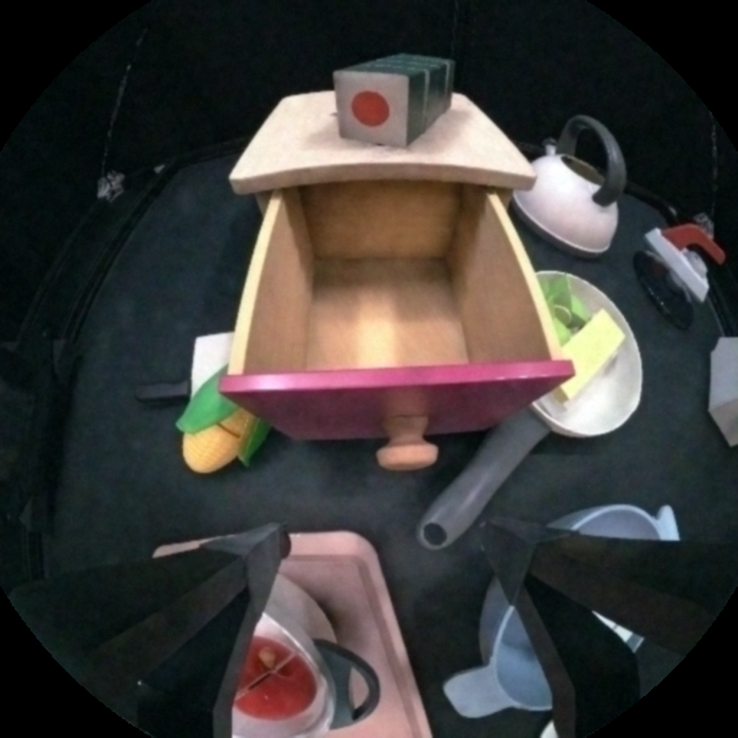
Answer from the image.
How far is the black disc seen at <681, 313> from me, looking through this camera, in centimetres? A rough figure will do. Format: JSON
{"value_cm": 19}

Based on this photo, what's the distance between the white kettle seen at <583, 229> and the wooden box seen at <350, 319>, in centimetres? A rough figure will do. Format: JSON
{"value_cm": 23}

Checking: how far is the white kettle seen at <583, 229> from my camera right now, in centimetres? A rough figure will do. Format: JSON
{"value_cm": 20}

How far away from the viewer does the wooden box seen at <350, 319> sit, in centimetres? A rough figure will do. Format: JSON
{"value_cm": 18}

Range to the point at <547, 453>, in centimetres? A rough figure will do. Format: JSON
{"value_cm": 16}

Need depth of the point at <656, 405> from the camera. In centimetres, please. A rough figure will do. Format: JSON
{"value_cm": 17}

